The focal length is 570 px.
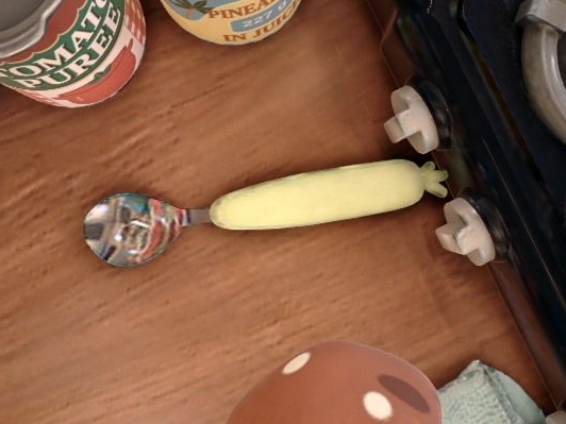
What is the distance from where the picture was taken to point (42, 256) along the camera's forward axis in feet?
0.806

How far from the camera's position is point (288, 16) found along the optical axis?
0.238 m

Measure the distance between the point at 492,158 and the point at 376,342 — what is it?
9.3 cm

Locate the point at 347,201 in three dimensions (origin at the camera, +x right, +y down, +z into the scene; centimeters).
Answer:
(2.6, -0.4, 22.9)

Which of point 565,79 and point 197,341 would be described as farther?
point 197,341

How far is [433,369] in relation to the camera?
0.799ft

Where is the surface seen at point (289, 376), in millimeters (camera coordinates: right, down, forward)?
(1, 34, 118)

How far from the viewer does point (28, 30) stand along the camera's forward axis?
16.6 cm

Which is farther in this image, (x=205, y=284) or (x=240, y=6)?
(x=205, y=284)

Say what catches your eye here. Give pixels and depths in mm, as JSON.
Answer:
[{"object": "spoon", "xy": [133, 234], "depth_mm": 241}]

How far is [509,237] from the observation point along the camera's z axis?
0.203 metres

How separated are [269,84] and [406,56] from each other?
6.1 centimetres

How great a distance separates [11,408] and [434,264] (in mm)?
190

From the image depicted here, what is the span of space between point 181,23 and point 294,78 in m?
0.052

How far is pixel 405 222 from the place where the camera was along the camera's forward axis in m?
0.244

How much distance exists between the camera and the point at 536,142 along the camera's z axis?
19.5 centimetres

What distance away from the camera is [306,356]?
12.2 centimetres

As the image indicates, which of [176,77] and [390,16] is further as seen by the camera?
[176,77]
